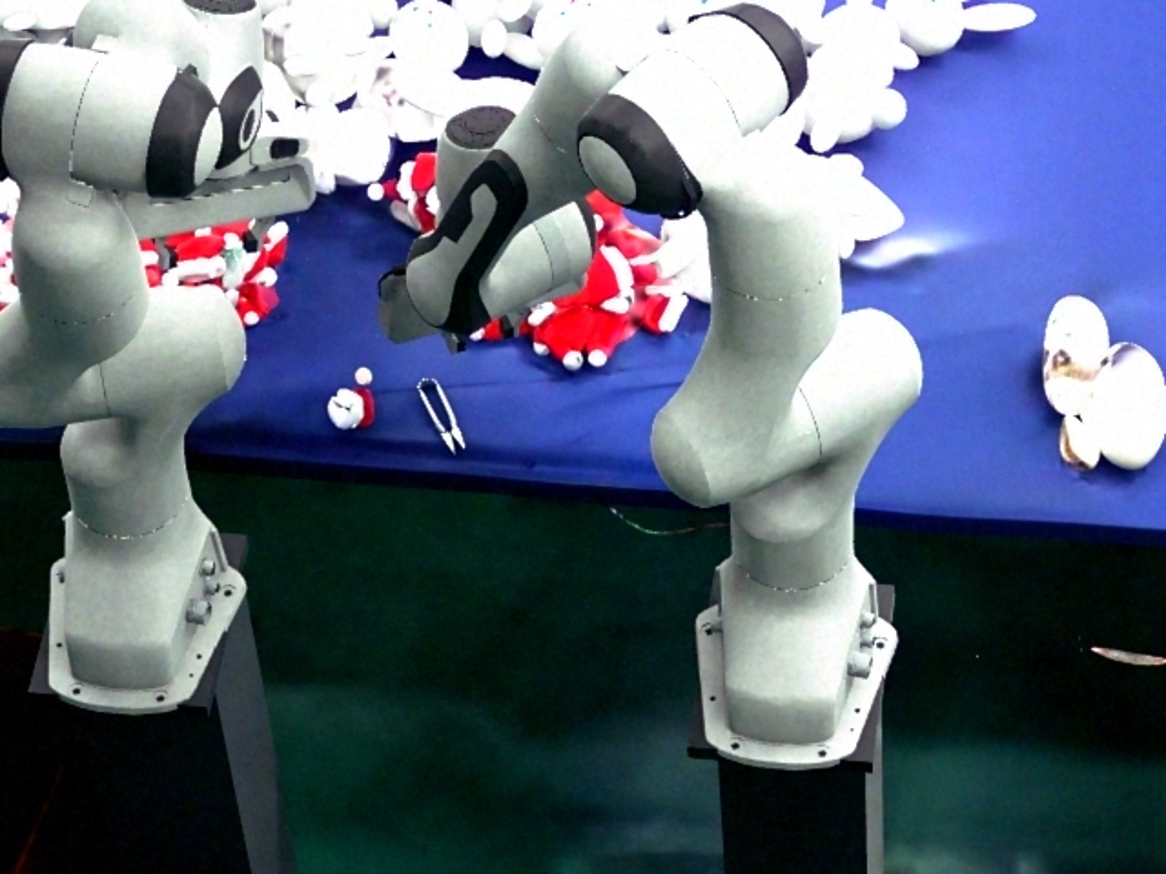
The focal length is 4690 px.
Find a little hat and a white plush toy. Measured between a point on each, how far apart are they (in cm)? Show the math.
Little hat: pixel (206, 252), depth ~ 463.0 cm
White plush toy: pixel (306, 46), depth ~ 479.5 cm
Gap in the image plane ~ 23.4 cm
Depth gap = 479.5 - 463.0 = 16.5 cm
Total distance = sqrt(gap in the image plane**2 + depth gap**2) = sqrt(23.4**2 + 16.5**2) = 28.6 cm
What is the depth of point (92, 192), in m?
3.922
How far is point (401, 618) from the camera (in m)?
5.293
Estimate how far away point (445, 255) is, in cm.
418.5
